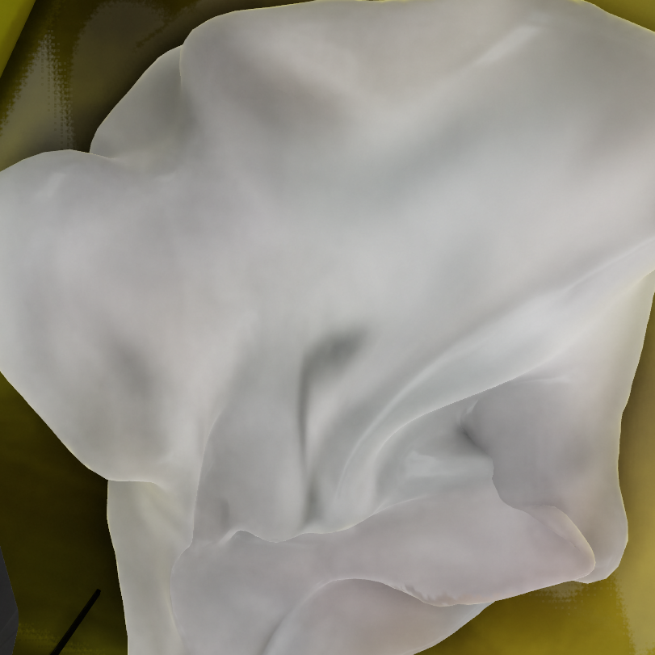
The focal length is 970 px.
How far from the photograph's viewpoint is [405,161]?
9.3 cm

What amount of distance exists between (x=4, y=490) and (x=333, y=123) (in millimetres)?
93

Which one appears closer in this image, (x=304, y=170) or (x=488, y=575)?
(x=304, y=170)

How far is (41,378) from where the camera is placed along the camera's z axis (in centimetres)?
10.3

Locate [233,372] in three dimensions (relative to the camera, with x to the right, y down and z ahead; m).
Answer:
(-0.011, 0.005, 0.114)

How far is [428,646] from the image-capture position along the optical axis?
15.8 centimetres

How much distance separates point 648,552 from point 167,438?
3.59 inches

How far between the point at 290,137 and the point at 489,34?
0.021m

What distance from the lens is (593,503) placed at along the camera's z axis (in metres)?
0.133

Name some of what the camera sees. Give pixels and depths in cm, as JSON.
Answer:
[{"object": "white crumpled cloth", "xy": [403, 309], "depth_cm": 10.0}]

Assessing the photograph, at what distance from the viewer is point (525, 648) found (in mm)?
177

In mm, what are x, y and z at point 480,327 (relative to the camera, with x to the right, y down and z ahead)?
(16, 0, 100)

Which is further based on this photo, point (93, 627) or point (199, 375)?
point (93, 627)

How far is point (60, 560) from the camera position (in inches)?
6.48

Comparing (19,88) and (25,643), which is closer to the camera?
(19,88)

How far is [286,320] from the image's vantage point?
110 mm

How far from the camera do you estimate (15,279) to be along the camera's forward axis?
0.096 metres

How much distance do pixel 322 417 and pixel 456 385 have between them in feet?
0.049
